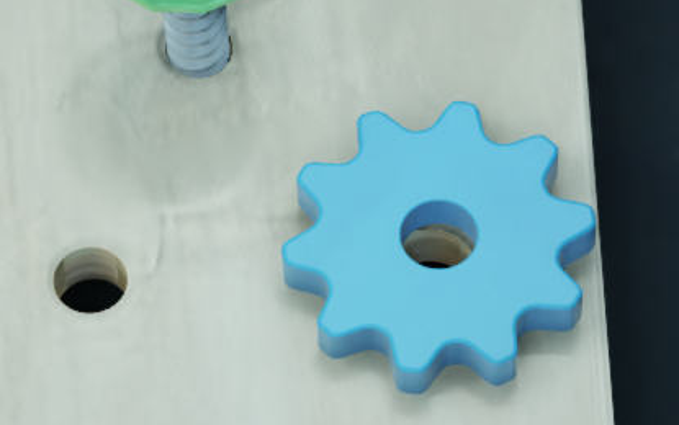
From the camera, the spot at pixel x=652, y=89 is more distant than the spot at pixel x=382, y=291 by seventeen centimetres.
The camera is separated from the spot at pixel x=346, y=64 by one hundred seventeen centimetres.
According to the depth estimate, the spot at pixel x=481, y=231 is one hundred fourteen centimetres from the camera.
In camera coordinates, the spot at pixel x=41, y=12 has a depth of one hundred seventeen centimetres.
